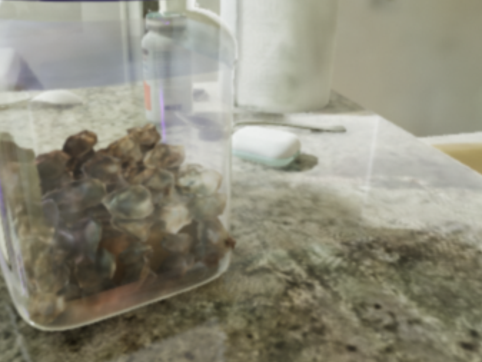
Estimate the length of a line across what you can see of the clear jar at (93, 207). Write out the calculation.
Physical span ≈ 14.3 cm
Opposite edges: (92, 1), (94, 321)
Span in pixels = √((94 − 92)² + (321 − 1)²) = 320 px
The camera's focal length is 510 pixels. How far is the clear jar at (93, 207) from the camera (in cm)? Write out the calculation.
Depth = focal length × physical span / span in pixels = 510 × 14.3 / 320 = 22.8 cm
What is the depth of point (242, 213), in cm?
35.6
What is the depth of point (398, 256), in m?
0.312
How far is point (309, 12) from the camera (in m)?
0.523
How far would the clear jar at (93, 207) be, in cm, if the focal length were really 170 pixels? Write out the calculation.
Depth = focal length × physical span / span in pixels = 170 × 14.3 / 320 = 7.6 cm
